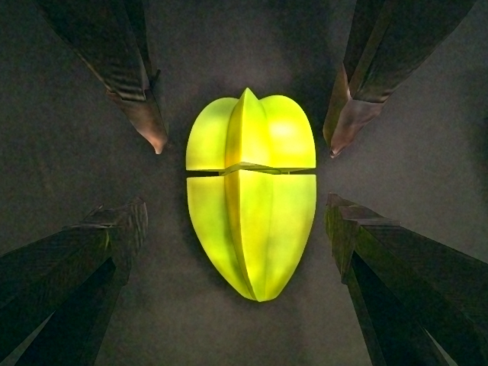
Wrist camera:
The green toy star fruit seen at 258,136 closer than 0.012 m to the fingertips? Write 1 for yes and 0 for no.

0

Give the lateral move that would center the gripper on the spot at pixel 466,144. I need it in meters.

It comes to 0.106 m right.

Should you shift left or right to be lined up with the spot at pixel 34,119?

Confirmed: left.

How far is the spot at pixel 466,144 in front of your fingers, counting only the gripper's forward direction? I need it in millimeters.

About 38 mm along the axis.

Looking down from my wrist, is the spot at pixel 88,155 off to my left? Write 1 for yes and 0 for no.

1

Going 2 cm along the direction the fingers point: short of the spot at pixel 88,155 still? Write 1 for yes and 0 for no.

1

